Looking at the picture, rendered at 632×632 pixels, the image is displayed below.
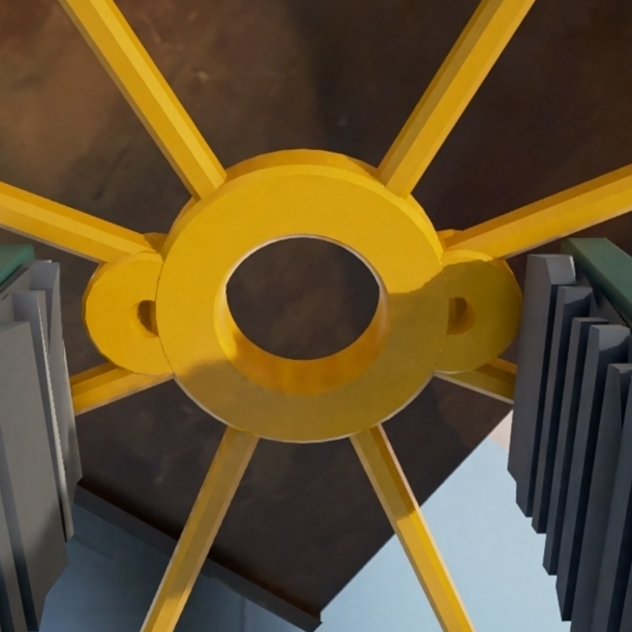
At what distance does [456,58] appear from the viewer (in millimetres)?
70

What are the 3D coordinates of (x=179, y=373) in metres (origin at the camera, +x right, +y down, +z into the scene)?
(-0.013, 0.006, 0.081)

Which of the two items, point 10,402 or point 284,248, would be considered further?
point 284,248

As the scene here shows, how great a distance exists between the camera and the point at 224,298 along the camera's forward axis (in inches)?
3.25

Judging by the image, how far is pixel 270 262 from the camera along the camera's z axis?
0.30m

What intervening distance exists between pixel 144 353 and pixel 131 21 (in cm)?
22.0

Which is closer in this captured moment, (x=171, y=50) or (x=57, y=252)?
(x=171, y=50)

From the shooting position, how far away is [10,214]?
75 millimetres

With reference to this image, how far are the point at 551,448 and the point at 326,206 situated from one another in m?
0.03

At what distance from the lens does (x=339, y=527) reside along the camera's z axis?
1.147 ft

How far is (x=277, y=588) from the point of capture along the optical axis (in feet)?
1.19

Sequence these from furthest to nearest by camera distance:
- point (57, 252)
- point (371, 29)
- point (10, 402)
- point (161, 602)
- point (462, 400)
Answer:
point (462, 400) → point (57, 252) → point (371, 29) → point (161, 602) → point (10, 402)

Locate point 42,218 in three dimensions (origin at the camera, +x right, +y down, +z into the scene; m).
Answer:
(-0.025, -0.009, 0.075)

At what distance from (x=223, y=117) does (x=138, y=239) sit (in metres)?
0.21

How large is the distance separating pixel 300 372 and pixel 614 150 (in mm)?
239

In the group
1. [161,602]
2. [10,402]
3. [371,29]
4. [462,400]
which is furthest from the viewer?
[462,400]

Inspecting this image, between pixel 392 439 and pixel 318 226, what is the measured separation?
0.27 m

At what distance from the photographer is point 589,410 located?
5.8 centimetres

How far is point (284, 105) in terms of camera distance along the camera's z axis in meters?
0.28

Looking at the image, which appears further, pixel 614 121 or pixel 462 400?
pixel 462 400

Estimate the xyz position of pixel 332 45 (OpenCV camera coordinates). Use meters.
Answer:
(0.005, -0.089, 0.275)

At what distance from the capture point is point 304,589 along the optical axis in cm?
36.2

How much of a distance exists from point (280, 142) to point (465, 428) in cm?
13.4
